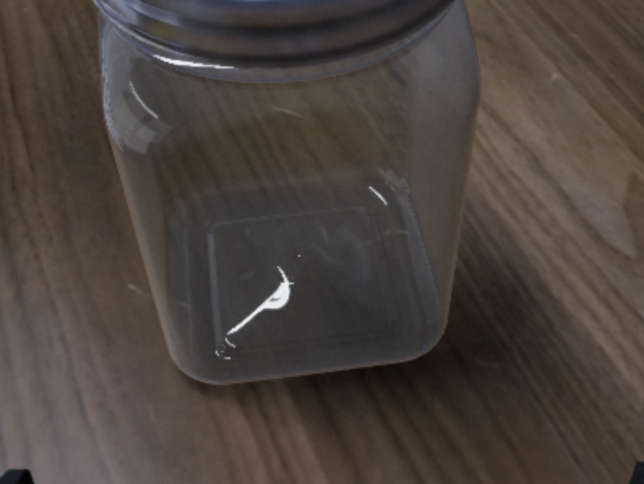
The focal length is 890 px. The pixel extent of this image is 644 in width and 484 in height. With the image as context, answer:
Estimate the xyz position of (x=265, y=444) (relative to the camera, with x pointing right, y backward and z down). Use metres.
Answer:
(-0.016, -0.246, 0.057)

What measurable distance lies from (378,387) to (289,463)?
3.6 centimetres

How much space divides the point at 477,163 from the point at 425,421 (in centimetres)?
10.9

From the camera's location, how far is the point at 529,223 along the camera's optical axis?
0.301 m

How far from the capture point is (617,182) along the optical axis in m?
0.313

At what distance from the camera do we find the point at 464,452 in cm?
24.3

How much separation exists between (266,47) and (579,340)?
148 mm

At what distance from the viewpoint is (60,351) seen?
269 millimetres

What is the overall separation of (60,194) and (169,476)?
0.121m

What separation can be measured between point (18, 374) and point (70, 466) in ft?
0.123

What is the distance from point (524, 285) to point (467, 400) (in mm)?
48

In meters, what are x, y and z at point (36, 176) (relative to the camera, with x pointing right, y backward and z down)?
(-0.103, -0.321, -0.023)

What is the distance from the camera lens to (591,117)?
0.336 m

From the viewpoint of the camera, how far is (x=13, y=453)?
246 millimetres

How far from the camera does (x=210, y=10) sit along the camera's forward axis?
0.542ft

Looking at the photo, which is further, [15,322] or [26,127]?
[26,127]

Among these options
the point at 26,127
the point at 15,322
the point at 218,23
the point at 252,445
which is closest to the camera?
the point at 218,23

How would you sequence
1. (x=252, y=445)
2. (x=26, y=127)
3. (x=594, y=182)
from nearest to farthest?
(x=252, y=445), (x=594, y=182), (x=26, y=127)

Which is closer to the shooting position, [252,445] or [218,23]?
[218,23]

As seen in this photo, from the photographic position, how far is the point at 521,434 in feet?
0.810

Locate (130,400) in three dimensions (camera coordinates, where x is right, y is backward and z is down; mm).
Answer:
(-56, -257, 46)

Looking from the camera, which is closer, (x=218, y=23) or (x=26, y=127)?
(x=218, y=23)

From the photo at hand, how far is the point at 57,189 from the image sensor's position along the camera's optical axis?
31.7cm
